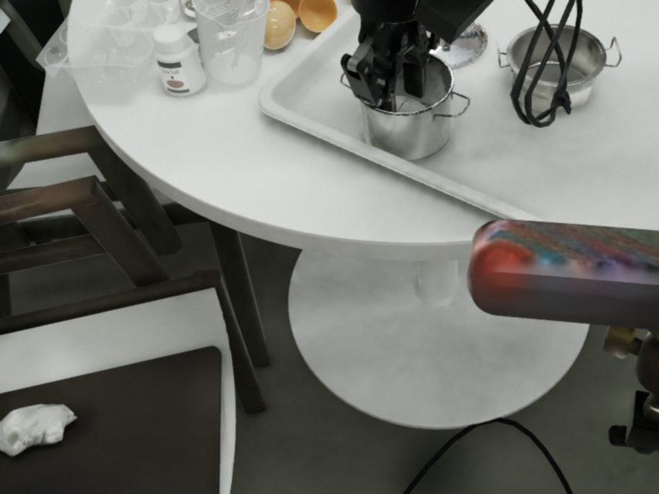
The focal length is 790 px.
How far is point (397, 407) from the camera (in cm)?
142.1
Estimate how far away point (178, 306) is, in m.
1.088
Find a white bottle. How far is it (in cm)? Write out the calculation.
Pixel: (180, 68)
Edge pixels: (160, 74), (200, 62)
Span in pixels = sqrt((200 - 160)^2 + (74 - 62)^2) = 42 px
True span ≈ 4.5 cm
Distance from the camera = focal length * true span / span in pixels = 790 * 4.5 / 42 = 84.6 cm
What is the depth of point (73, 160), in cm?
135.0
